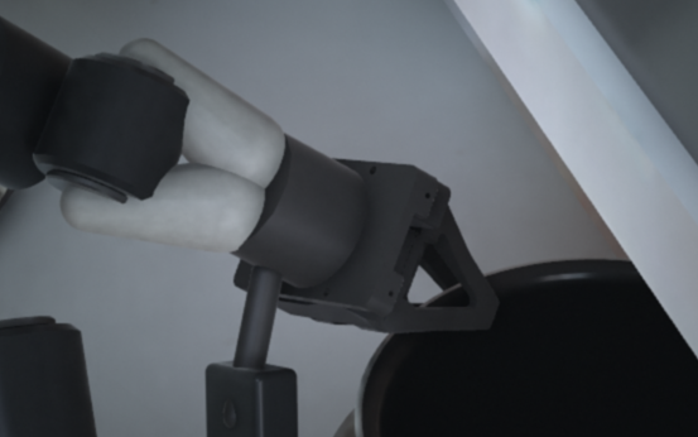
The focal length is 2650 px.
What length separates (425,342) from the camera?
1.197 meters

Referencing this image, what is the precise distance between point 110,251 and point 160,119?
1.823ft

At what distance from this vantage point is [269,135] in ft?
3.662

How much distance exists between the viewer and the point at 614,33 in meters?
0.849

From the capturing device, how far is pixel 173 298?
1617mm

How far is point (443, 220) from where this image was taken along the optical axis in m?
1.165

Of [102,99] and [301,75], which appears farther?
[301,75]

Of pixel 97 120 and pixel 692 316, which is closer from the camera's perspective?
pixel 692 316

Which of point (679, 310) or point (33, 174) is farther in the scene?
point (33, 174)

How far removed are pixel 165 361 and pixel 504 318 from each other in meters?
0.392

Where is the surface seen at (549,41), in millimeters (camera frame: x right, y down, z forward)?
(67, -59, 880)

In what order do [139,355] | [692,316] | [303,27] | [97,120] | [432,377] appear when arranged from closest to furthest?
[692,316]
[97,120]
[432,377]
[139,355]
[303,27]

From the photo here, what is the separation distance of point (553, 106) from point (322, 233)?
0.826 feet

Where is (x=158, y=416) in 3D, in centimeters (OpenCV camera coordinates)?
(-11.0, 11.4, 153.4)

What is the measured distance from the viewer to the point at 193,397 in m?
1.547

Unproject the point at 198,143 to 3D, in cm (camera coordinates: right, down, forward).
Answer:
(-6.3, -3.2, 111.5)

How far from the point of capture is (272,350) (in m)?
1.580

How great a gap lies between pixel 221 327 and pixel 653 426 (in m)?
0.400

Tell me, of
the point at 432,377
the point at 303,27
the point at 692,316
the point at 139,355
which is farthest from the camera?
the point at 303,27

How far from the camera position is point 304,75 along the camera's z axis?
1.802 metres

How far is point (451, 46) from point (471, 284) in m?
0.654

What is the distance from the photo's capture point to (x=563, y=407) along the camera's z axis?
1264 mm

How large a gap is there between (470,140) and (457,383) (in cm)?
53.3
